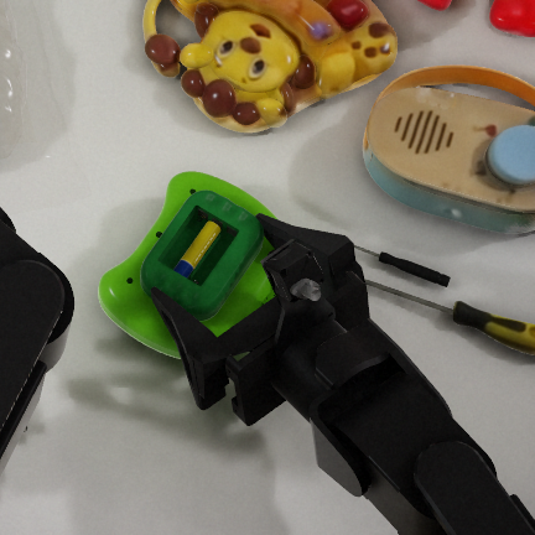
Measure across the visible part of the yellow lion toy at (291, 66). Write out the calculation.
Physical size ~ 15.7 cm
Endpoints: (153, 66), (391, 66)
Size in the image = 391 - 153 = 238 px
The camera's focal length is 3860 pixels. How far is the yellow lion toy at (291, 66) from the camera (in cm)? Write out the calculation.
Distance from the camera = focal length * physical size / size in the image = 3860 * 15.7 / 238 = 254.6 cm
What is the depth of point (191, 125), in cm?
255.2
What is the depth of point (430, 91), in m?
2.529
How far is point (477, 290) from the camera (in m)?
2.509
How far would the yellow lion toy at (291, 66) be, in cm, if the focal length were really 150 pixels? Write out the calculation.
Distance from the camera = focal length * physical size / size in the image = 150 * 15.7 / 238 = 9.9 cm
